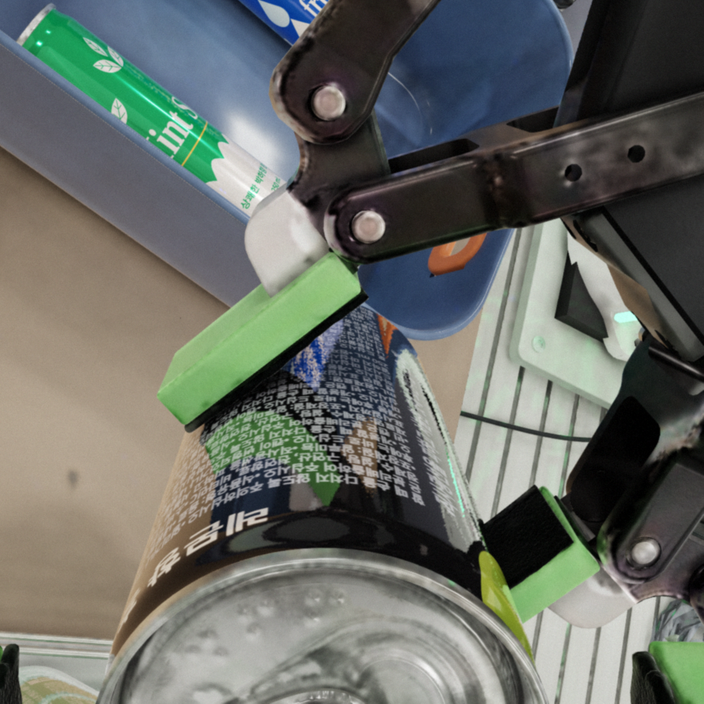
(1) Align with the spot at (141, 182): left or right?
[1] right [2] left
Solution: [2]
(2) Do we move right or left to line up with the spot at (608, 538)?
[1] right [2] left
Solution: [1]
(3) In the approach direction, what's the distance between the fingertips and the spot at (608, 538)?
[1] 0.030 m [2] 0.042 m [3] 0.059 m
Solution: [1]
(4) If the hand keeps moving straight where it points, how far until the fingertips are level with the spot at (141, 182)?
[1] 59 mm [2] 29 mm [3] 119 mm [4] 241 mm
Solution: [4]
